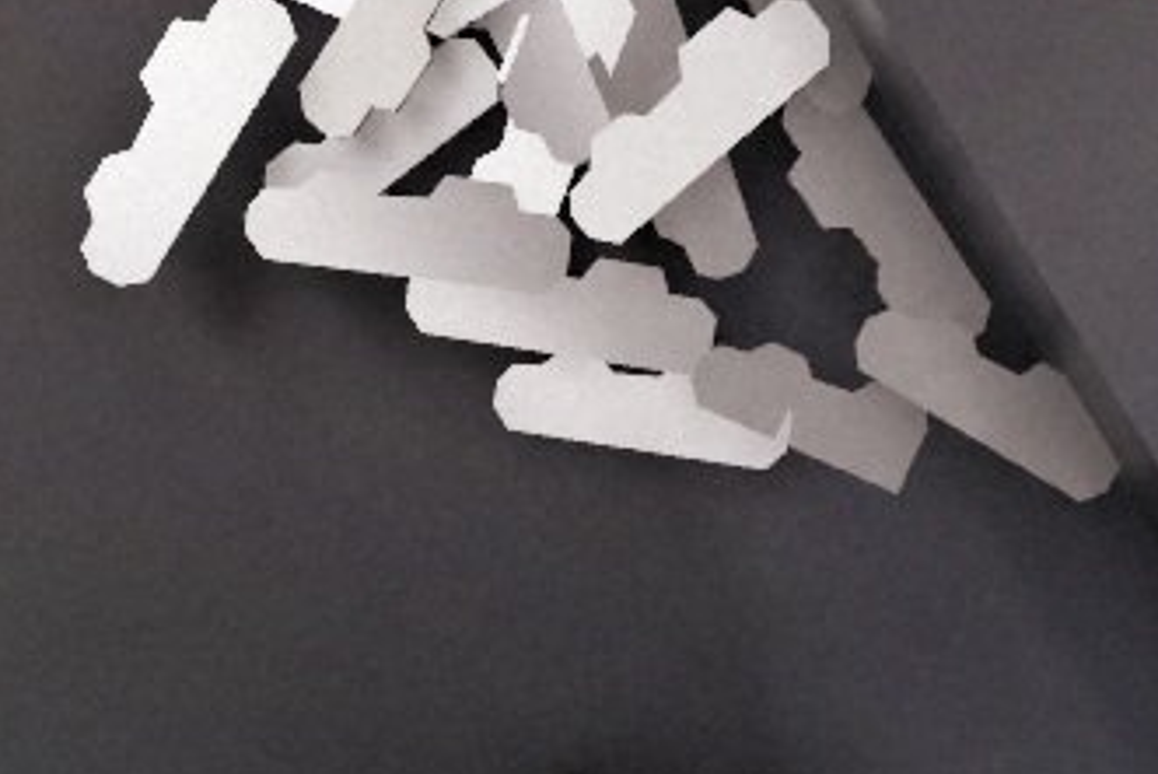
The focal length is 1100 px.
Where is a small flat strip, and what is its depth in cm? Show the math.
Location: (627, 187)
Edges: (570, 214), (810, 7)
Size in pixels = sqrt((810 - 570)^2 + (214 - 7)^2) = 317 px
Real size: about 1.7 cm
Distance = focal length * real size / size in pixels = 1100 * 1.7 / 317 = 5.9 cm
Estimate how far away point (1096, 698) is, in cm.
6.4
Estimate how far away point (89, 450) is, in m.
0.063
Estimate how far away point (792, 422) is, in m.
0.061
